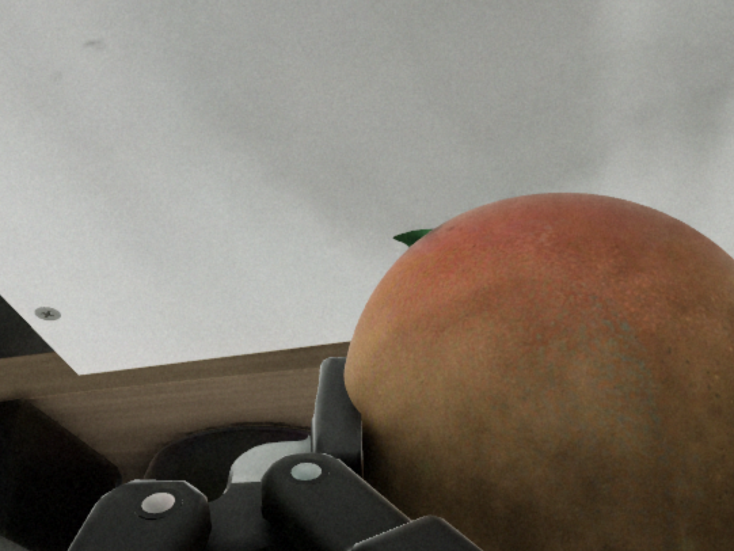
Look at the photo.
The z-distance from the camera to the spot at (x=543, y=463) is 0.118 metres.
The distance between the lens and the spot at (x=730, y=209) is 0.247 metres.
From the viewpoint of this photo, the spot at (x=305, y=500) is 0.110 metres away.
